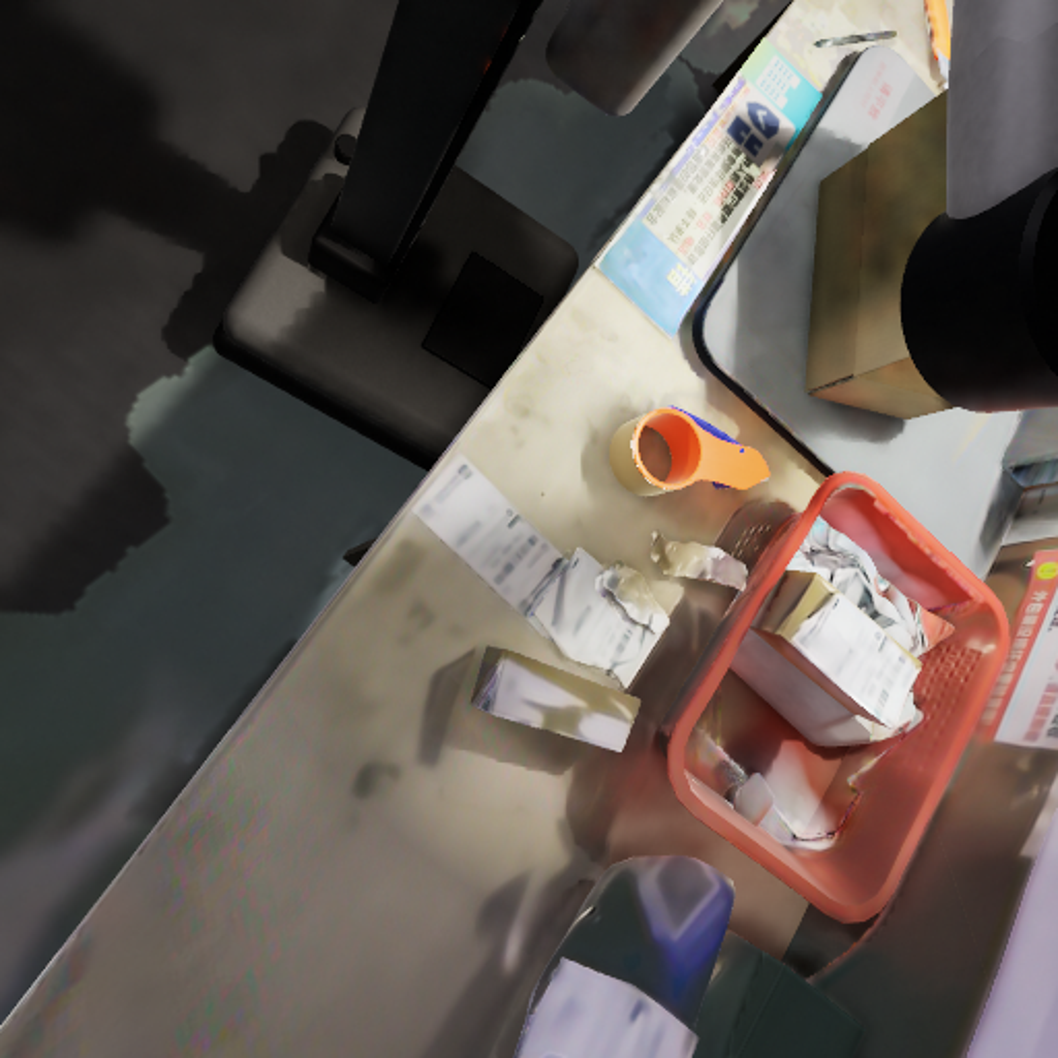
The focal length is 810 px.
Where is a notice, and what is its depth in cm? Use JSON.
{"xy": [744, 145], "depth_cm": 93.5}
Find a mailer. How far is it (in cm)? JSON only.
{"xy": [649, 984], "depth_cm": 67.7}
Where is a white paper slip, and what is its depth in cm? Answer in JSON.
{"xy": [465, 519], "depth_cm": 77.5}
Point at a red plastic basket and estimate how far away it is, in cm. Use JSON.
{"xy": [848, 819], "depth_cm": 85.3}
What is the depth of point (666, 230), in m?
0.886
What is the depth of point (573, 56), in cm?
68.7
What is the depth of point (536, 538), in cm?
79.9
